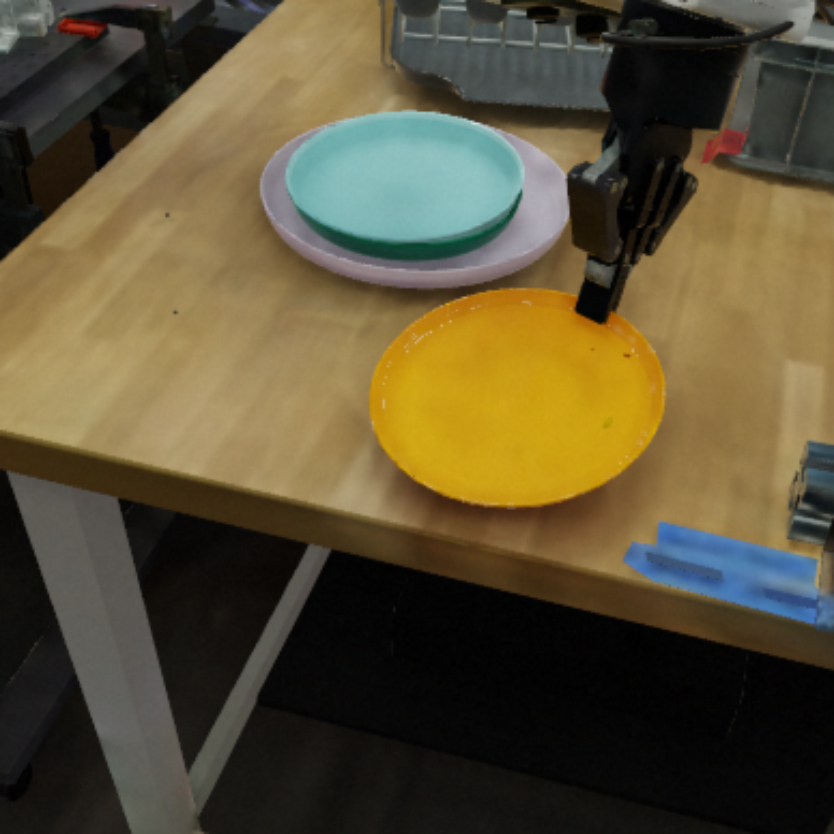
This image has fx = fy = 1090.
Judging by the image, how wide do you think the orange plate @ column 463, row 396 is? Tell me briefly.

17.9 centimeters or so.

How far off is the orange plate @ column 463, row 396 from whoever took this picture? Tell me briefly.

66.3 centimeters from the camera.

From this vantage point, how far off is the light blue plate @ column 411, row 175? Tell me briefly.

The camera is 88.6 centimeters from the light blue plate @ column 411, row 175.

